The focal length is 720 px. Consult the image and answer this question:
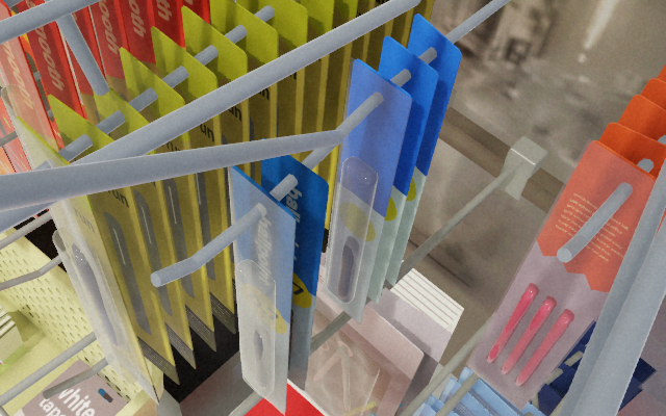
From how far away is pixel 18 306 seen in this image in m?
0.81

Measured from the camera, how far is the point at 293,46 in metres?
0.29

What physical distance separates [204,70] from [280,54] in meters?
0.05

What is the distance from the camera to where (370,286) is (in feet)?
1.33

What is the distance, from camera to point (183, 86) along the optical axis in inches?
10.98

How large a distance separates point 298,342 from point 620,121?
17.3 centimetres

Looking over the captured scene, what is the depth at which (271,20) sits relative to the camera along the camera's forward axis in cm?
29.0

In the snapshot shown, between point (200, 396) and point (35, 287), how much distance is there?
19.4cm

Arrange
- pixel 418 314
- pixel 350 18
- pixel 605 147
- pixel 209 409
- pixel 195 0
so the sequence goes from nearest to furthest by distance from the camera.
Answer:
1. pixel 605 147
2. pixel 350 18
3. pixel 195 0
4. pixel 418 314
5. pixel 209 409

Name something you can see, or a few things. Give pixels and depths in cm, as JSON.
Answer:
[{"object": "blue pen packets", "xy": [375, 155], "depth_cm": 29.1}, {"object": "yellow packets", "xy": [79, 228], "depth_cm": 26.2}]

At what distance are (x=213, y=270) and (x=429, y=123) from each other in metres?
0.14

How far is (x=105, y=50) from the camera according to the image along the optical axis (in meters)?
0.35

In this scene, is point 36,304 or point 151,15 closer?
point 151,15

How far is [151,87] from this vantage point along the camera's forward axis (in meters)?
0.26

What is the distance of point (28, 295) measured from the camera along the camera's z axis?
750 millimetres

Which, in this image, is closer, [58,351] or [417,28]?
[417,28]

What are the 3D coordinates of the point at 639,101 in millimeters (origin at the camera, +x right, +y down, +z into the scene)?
(109, -38, 258)

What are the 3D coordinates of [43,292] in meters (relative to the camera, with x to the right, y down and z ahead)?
(-0.283, 0.083, 0.706)
